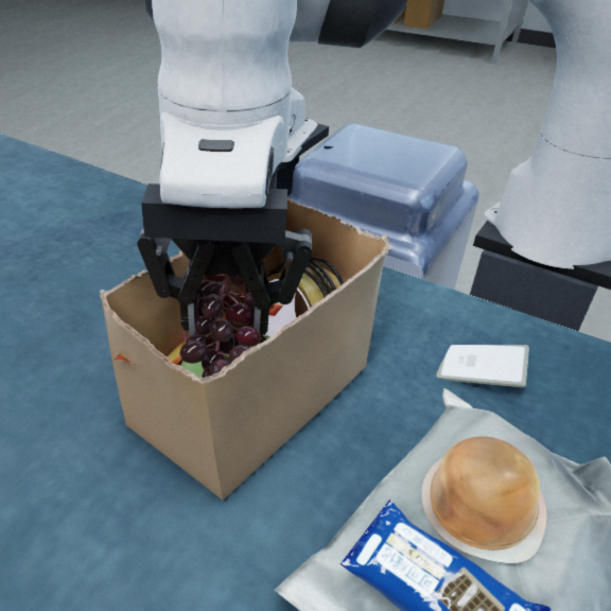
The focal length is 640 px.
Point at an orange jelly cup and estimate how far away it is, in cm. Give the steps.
Pixel: (494, 491)
Edges: (468, 553), (505, 441)
Size in pixels = sqrt((505 - 468)**2 + (553 - 441)**2) = 118 px
Real size ~ 8.5 cm
Distance = focal length * real size / size in pixels = 640 * 8.5 / 118 = 46.1 cm
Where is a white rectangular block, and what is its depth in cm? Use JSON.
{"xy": [489, 364], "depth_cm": 65.1}
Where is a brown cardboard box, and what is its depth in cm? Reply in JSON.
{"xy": [162, 394], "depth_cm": 50.5}
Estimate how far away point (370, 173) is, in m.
0.948
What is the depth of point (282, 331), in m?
0.479
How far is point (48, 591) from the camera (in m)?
0.486
